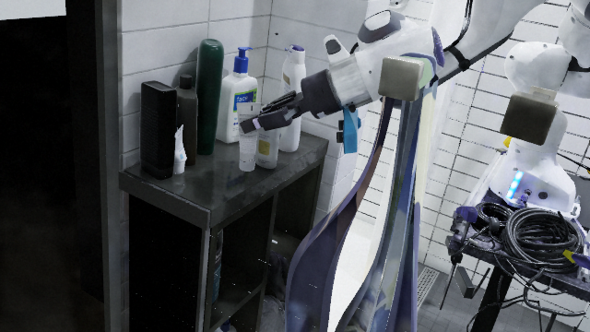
> between the white tube seen at (249, 153) and the spot at (469, 165) which is further from camera
the spot at (469, 165)
> What is the true 3D distance from the black bottle seen at (156, 102) to the dark green bottle seen at (207, 110)?
0.14m
> distance camera the dark green bottle seen at (207, 110)
0.99m
> From where this photo was taken, how far away is the black bottle seen at (156, 102)?
0.86m
> How far off is the spot at (8, 268) from whoever took this picture?
2.09m
> Straight-line distance, the white tube seen at (249, 153) to the spot at (299, 22)?
0.41m
